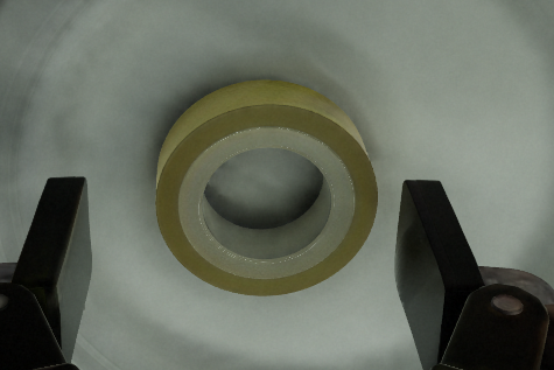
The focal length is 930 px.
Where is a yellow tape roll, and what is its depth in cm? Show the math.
Location: (237, 106)
Opposite edges: (156, 187), (377, 187)
Span in pixels = 377 - 156 = 221 px
Actual span ≈ 4.5 cm
Distance = focal length · actual span / span in pixels = 930 · 4.5 / 221 = 18.9 cm
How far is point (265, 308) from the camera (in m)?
0.219
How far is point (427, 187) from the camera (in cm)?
16.9
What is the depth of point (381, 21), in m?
0.186
